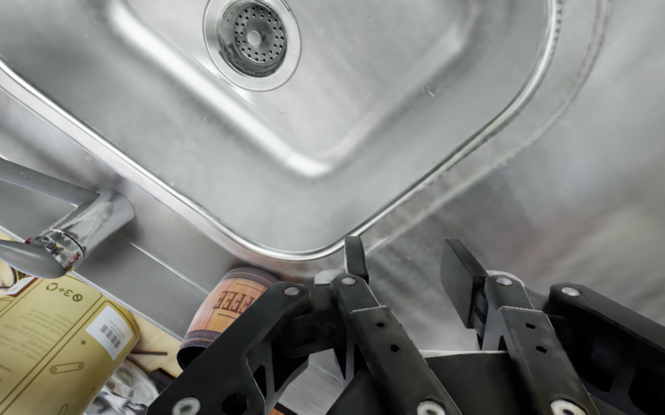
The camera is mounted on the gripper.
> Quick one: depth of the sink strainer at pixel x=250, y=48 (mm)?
466 mm
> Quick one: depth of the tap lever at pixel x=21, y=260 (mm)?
325 mm
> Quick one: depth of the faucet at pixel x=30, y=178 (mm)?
344 mm
